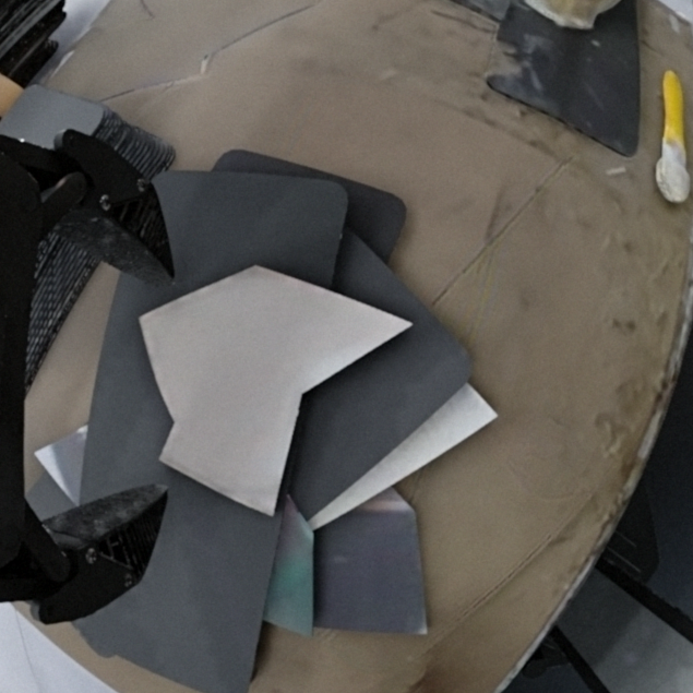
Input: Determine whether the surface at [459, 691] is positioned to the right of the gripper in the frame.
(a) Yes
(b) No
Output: (a)
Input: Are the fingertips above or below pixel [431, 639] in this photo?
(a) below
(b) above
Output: (b)
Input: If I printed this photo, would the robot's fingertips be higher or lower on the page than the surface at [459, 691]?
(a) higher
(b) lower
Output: (a)
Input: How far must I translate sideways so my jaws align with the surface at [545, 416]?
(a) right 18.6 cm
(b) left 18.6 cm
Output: (a)
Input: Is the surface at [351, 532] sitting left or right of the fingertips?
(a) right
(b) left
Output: (a)
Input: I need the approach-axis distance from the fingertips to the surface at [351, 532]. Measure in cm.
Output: 0.7 cm
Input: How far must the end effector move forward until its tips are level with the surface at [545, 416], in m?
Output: 0.010 m
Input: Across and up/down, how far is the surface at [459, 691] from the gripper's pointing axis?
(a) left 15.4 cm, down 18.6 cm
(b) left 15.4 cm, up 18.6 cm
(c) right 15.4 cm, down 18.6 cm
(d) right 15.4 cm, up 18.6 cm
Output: (c)
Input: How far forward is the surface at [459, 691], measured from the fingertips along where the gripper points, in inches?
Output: 0.5 in
